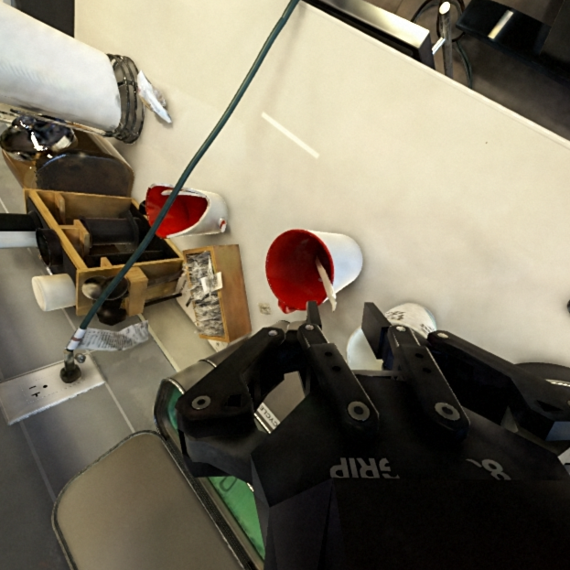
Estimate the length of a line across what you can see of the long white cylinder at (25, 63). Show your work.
True span ≈ 15.1 cm
Edges: (6, 104), (45, 24)
Span in pixels = √((45 - 6)² + (104 - 24)²) = 89 px
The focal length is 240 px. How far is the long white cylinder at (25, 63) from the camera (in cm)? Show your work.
Distance = focal length × true span / span in pixels = 240 × 15.1 / 89 = 40.7 cm
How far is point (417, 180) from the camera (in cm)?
27.8
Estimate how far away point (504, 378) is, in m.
0.092
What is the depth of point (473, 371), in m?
0.103
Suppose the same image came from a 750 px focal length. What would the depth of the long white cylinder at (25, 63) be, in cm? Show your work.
Distance = focal length × true span / span in pixels = 750 × 15.1 / 89 = 127.2 cm
